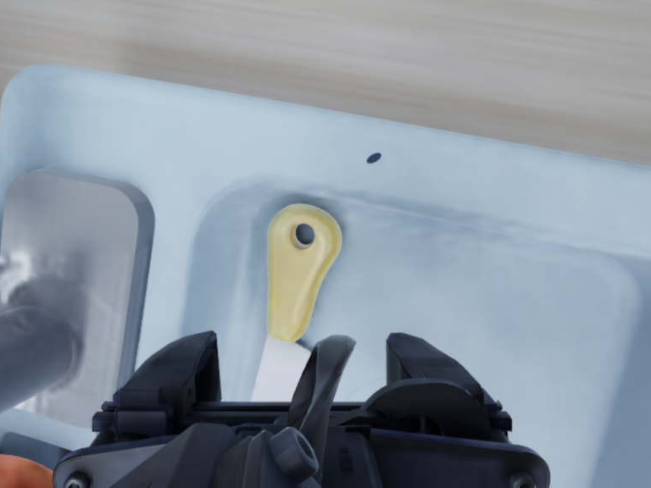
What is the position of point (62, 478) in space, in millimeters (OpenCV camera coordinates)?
(-54, 48, 112)

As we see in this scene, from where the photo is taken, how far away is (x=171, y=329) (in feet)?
0.632

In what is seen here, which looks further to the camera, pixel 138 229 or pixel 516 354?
pixel 516 354

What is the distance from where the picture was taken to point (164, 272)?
0.622 feet

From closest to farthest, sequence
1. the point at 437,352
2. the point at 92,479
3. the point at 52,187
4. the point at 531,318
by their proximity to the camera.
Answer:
the point at 92,479
the point at 437,352
the point at 52,187
the point at 531,318

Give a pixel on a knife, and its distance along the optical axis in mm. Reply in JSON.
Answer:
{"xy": [284, 358], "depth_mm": 241}

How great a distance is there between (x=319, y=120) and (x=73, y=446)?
5.90 inches

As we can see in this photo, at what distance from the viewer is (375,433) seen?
115 millimetres

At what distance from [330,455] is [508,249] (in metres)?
0.147

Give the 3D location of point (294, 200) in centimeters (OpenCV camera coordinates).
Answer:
(-1.3, -1.8, 23.5)

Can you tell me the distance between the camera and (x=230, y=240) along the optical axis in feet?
0.714

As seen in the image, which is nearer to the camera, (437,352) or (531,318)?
(437,352)

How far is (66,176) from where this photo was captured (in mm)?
182

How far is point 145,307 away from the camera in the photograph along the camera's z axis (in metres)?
0.192

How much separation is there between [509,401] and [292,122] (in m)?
0.147

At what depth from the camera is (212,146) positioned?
18.1 centimetres

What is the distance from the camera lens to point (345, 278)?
0.237 m

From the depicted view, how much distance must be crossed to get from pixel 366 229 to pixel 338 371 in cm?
16.4
